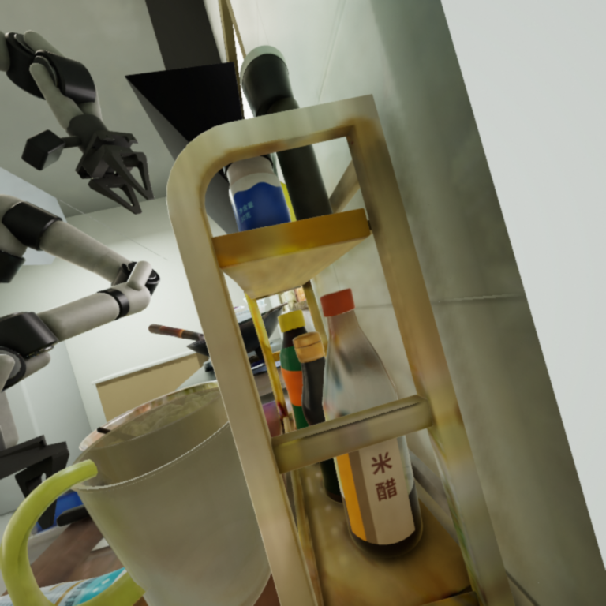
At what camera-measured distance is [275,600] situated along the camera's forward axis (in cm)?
20.5

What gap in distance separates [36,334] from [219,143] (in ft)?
1.299

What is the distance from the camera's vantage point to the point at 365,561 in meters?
0.225

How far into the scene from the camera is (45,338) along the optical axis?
0.353 meters

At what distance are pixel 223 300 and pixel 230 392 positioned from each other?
58 mm

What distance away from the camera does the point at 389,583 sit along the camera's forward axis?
0.669ft

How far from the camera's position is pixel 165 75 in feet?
2.222

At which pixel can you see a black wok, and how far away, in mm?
(192,335), 938 mm

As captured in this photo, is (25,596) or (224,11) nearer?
(25,596)

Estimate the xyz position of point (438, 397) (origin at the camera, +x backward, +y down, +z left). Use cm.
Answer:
(-17.2, 6.5, -9.3)

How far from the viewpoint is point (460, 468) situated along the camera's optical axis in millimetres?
172

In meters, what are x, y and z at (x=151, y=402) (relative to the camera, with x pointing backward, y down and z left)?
(-0.619, 0.248, 0.377)

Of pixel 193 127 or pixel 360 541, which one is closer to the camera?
pixel 360 541

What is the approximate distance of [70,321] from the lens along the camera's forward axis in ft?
1.308

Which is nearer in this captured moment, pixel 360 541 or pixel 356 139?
pixel 356 139

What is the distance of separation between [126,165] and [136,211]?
7.6 centimetres

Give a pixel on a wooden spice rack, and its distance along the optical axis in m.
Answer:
[281,261], 0.206 m

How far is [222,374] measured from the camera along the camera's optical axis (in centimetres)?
15.5

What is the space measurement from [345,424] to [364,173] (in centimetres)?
17.3
